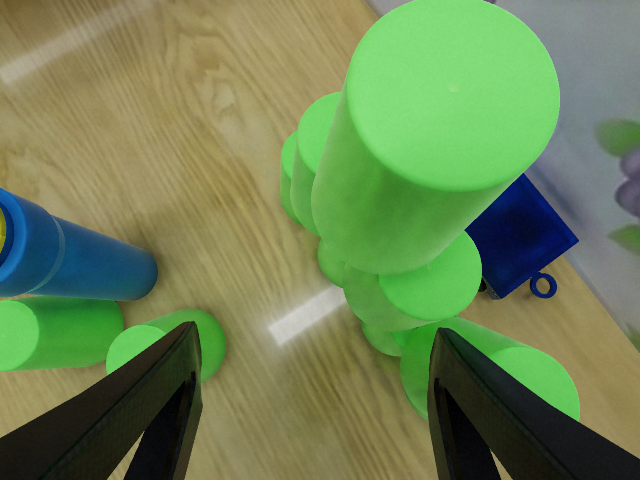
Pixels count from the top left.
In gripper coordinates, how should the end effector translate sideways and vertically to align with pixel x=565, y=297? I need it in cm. right: 20.6; down: 12.9
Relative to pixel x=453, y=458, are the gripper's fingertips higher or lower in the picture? higher
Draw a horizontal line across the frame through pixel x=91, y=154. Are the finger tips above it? no
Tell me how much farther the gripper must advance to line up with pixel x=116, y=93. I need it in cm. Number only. 30.2
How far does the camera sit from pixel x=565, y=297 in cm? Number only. 32.4
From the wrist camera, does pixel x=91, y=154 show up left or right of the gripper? left
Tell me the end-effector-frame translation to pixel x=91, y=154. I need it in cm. left: 20.0; down: 3.3; forward: 26.5
